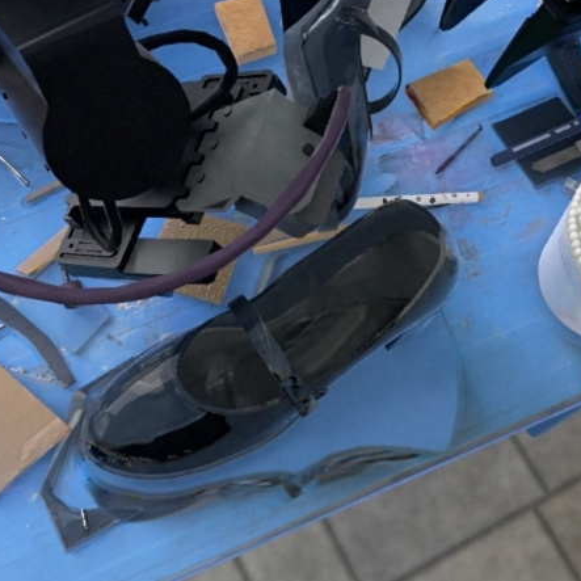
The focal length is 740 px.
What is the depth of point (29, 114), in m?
0.26
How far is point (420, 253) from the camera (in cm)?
44.6
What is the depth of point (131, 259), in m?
0.39
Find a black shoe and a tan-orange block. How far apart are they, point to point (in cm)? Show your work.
Black shoe: at (192, 378), depth ≈ 46.5 cm
Tan-orange block: at (257, 36), depth ≈ 56.0 cm
Gap in the image plane ≈ 25.2 cm
Depth gap = 56.0 - 46.5 = 9.5 cm
Distance = √(gap in the image plane² + depth gap²) = √(25.2² + 9.5²) = 26.9 cm
